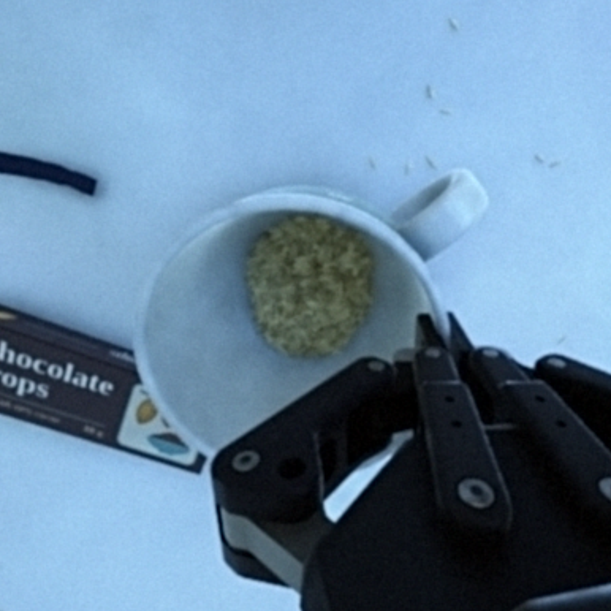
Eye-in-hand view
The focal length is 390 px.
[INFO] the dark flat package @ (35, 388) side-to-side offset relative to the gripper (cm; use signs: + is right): -22.5
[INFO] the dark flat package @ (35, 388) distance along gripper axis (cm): 5.0
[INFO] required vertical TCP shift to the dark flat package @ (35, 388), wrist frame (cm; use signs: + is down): 5.9
